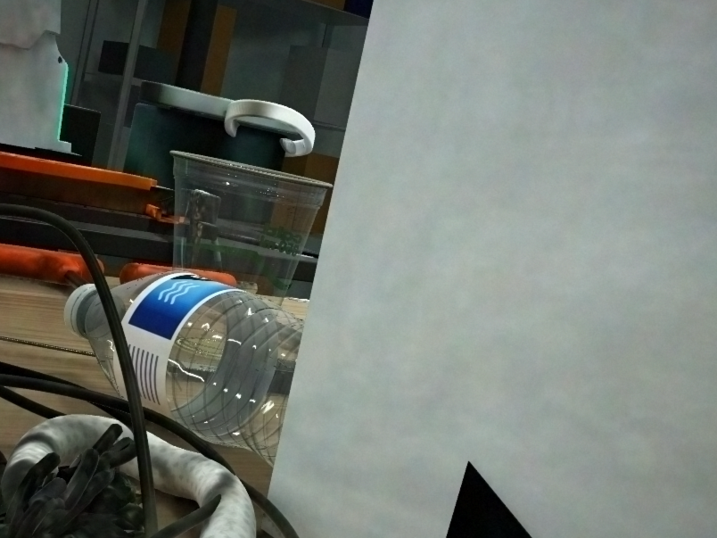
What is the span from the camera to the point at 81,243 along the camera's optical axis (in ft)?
1.35

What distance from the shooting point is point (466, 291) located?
1.081ft

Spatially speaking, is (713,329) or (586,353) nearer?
(713,329)

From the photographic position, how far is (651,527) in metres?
0.27

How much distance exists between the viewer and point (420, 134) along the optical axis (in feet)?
1.16

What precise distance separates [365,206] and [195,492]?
110 mm

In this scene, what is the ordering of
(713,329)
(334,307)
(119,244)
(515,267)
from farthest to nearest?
(119,244), (334,307), (515,267), (713,329)

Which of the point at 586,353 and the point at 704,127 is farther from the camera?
the point at 586,353

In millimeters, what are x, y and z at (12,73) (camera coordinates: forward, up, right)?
(1031, 171, -303)

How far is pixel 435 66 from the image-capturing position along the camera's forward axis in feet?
1.16

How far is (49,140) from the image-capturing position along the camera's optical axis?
1082 mm

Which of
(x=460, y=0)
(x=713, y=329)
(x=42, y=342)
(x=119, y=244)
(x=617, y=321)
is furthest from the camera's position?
(x=119, y=244)

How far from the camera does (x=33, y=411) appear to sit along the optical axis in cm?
43.3

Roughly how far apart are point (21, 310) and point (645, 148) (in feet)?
1.63

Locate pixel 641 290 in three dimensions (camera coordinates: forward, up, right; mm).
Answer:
(280, -5, 67)

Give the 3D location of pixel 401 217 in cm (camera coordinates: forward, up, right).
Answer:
(35.7, 1.6, 1.3)

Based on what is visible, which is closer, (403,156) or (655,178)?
(655,178)

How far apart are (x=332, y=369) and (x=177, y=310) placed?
0.411 feet

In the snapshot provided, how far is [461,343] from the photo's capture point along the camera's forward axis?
1.079 ft

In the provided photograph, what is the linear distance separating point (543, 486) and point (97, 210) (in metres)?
0.76

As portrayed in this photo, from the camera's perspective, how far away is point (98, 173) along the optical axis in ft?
3.30

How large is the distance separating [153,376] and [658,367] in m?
0.26

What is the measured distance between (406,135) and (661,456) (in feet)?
0.44
